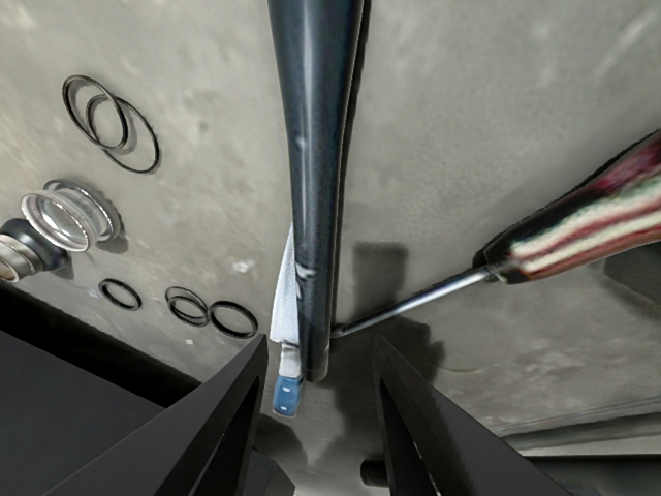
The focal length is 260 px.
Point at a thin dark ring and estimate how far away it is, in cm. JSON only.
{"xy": [230, 305], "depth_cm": 20.1}
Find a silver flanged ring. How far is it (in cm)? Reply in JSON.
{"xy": [35, 205], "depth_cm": 16.2}
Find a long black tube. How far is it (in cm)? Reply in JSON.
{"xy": [316, 75], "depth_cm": 8.1}
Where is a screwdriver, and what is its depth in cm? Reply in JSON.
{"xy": [619, 208], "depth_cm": 8.7}
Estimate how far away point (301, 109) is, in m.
0.087
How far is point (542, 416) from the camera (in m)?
0.206
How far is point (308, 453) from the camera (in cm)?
38.0
